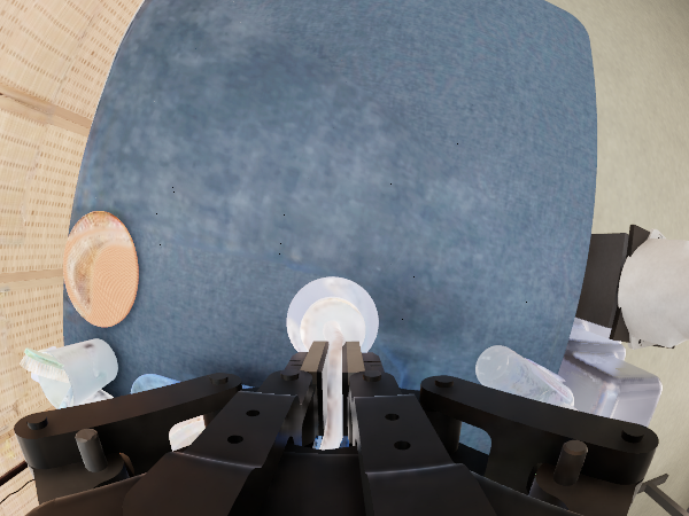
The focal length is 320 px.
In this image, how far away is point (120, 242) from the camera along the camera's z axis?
1.115ft

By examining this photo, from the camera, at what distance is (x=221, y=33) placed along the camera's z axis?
333 millimetres

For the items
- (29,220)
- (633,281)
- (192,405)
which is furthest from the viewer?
(29,220)

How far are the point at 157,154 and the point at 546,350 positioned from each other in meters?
0.552

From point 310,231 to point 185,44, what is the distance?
0.326 m

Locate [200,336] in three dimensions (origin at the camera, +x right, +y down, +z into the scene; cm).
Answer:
(-17.3, 9.4, 34.7)

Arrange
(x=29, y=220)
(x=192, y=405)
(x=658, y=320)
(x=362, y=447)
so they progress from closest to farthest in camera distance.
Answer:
(x=362, y=447) → (x=192, y=405) → (x=658, y=320) → (x=29, y=220)

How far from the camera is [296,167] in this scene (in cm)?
33.8

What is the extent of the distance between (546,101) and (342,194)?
0.990ft

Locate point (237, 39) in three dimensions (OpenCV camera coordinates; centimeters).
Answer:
(-14.1, -28.7, 33.3)

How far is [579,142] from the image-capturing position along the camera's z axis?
0.328 m

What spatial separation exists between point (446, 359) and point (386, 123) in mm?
278

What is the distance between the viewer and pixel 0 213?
1.632 feet

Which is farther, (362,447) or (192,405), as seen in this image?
(192,405)

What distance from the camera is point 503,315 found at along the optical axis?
339mm

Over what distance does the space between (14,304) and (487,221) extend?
3.998ft

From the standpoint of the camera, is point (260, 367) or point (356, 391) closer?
point (356, 391)

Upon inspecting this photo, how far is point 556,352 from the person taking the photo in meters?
0.339

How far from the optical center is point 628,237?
1.090ft

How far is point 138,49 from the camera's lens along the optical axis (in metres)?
0.336

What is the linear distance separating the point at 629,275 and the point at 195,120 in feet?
1.995

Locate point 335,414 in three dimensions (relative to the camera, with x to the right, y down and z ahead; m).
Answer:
(-0.003, 0.054, 0.101)

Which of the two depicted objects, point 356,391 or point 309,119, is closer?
point 356,391
